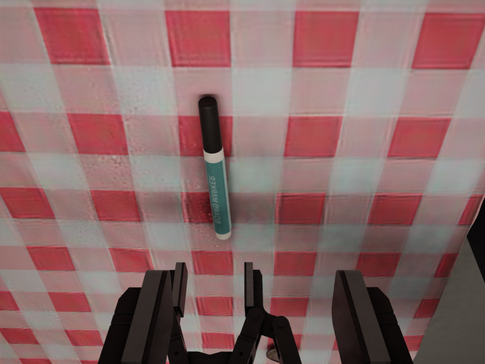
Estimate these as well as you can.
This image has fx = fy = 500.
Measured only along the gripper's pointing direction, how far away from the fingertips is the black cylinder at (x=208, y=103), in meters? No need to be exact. 0.21 meters
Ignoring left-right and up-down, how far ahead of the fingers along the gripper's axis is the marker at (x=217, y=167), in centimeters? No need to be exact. 22 centimeters
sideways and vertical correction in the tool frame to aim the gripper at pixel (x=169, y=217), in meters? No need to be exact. left 0.07 meters, down 0.14 meters
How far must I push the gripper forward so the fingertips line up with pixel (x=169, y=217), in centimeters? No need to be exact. 26 centimeters
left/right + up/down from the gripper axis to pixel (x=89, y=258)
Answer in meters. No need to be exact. left 0.16 meters, down 0.20 meters
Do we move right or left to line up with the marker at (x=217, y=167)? left
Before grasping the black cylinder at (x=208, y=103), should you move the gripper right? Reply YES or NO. NO
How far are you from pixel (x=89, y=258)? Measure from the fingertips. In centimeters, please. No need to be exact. 38 centimeters
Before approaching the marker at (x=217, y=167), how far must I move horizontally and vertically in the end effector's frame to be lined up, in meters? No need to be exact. left 0.02 meters, down 0.07 meters
